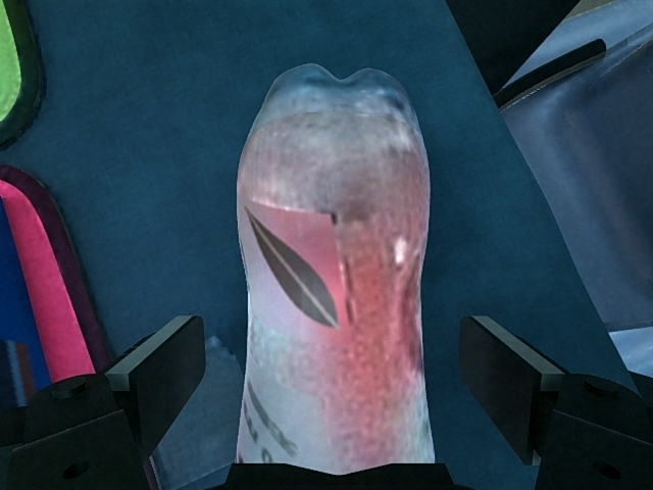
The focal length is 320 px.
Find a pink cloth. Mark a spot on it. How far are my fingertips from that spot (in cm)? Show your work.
Where the fingertips would meet: pixel (331, 335), depth ≈ 11.2 cm
Pink cloth: pixel (45, 237), depth ≈ 14.4 cm
Ahead = object depth - fingertip depth = 14.4 - 11.2 = 3.2 cm
Right of the fingertips ≈ -12.9 cm
Down from the fingertips ≈ -3.5 cm
Distance = sqrt(ahead^2 + right^2 + down^2) = sqrt(3.2^2 + (-12.9)^2 + (-3.5)^2) = 13.7 cm
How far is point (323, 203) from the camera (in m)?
0.081
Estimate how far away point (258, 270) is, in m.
0.091
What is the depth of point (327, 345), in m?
0.080
